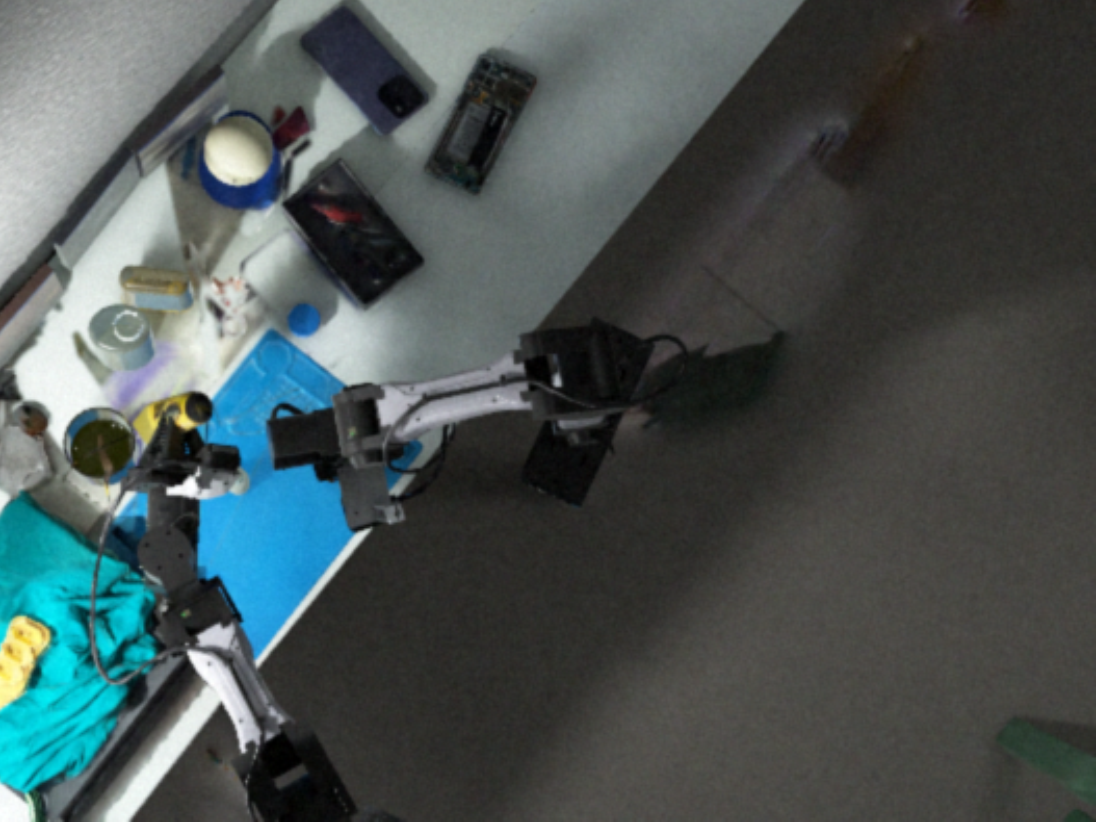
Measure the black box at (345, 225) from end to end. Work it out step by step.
True span ≈ 16.2 cm
Edge pixels: (310, 181), (395, 287)
Span in pixels = √((395 - 310)² + (287 - 181)²) = 136 px
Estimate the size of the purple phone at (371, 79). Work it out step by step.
True span ≈ 15.6 cm
Edge pixels: (318, 20), (407, 118)
Span in pixels = √((407 - 318)² + (118 - 20)²) = 132 px
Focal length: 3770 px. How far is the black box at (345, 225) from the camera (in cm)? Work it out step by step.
Distance = focal length × true span / span in pixels = 3770 × 16.2 / 136 = 449.1 cm
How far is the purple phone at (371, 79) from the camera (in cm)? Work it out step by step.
Distance = focal length × true span / span in pixels = 3770 × 15.6 / 132 = 445.5 cm
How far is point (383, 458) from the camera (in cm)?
401.0
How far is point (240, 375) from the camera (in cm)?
437.6
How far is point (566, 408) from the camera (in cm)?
392.3
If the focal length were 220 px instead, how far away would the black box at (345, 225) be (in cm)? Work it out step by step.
Distance = focal length × true span / span in pixels = 220 × 16.2 / 136 = 26.2 cm
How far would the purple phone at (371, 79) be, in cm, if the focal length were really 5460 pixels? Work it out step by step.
Distance = focal length × true span / span in pixels = 5460 × 15.6 / 132 = 645.3 cm
